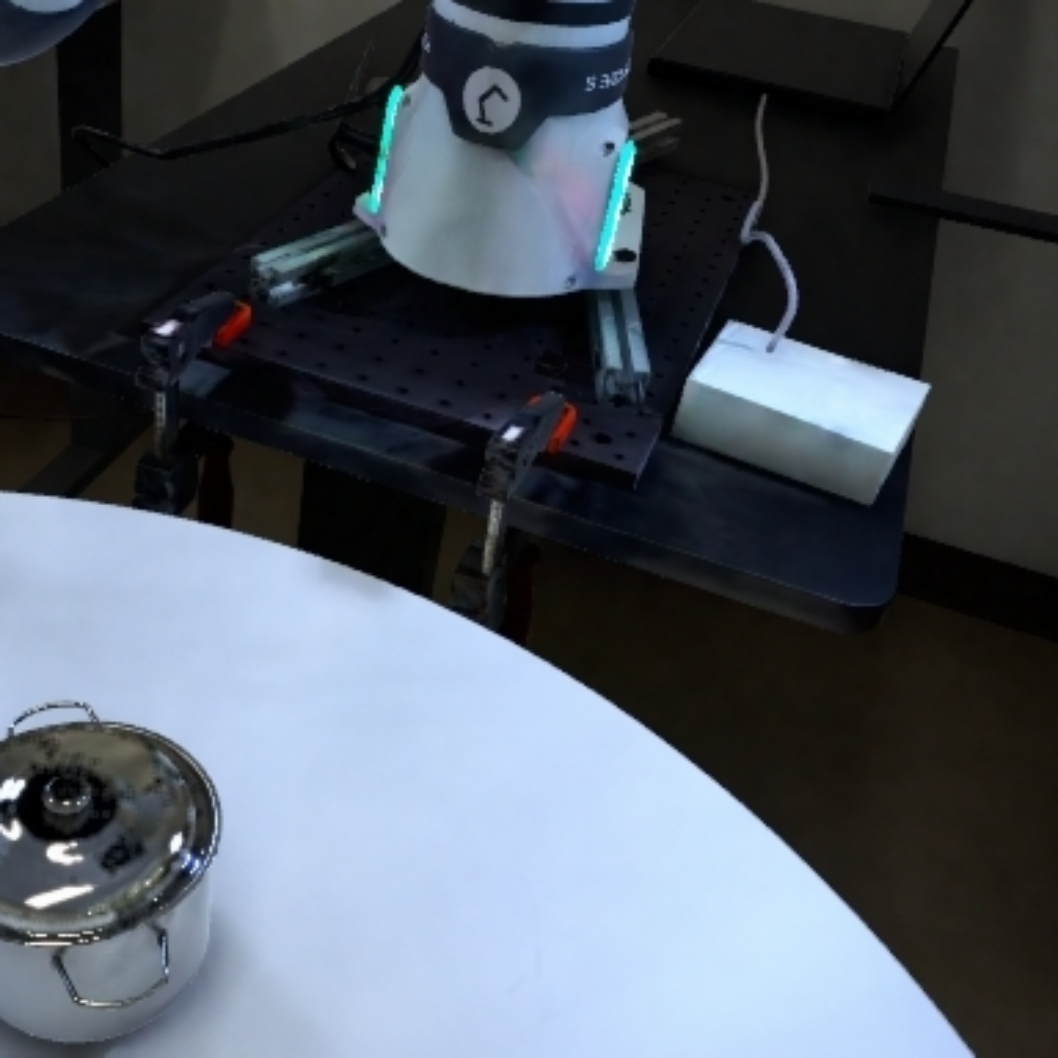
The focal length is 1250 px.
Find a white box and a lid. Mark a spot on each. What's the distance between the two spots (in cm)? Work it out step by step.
White box: pixel (863, 436), depth ≈ 67.2 cm
Lid: pixel (86, 863), depth ≈ 40.7 cm
Difference across the image ≈ 39.3 cm
Depth difference = 67.2 - 40.7 = 26.5 cm
Straight-line distance = √(difference across the image² + depth difference²) = √(39.3² + 26.5²) = 47.4 cm
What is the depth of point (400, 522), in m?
0.793
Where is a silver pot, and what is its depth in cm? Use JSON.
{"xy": [59, 987], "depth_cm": 41.6}
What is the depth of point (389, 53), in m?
1.256
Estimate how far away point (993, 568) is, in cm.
185.0
